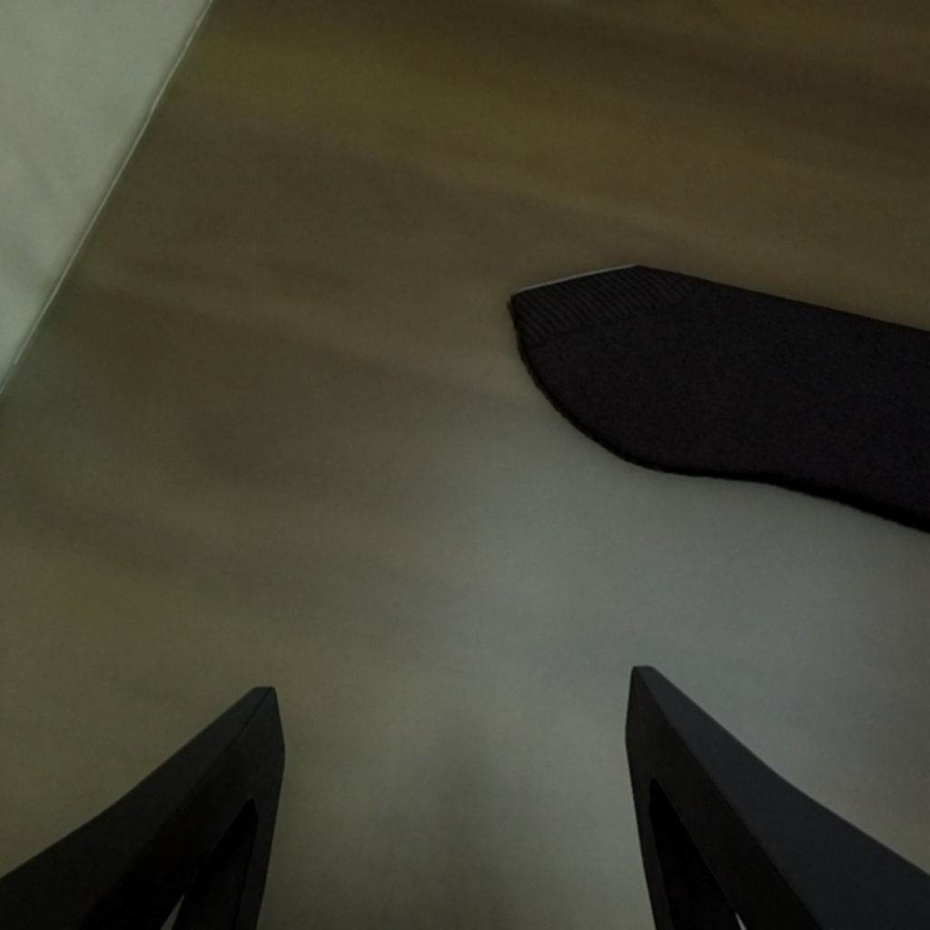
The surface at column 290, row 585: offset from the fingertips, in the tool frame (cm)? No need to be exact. left: 4 cm, down: 4 cm, forward: 8 cm
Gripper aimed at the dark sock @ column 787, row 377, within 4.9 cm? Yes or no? no
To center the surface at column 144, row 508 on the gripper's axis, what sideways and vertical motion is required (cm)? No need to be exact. left: 9 cm, down: 2 cm
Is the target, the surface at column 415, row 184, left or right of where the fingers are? left
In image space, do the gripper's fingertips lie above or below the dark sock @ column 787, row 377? below
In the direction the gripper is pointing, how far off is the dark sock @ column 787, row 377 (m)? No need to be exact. approx. 0.11 m
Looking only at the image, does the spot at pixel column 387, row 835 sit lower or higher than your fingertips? lower
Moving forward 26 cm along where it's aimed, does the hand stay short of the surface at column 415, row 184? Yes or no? no
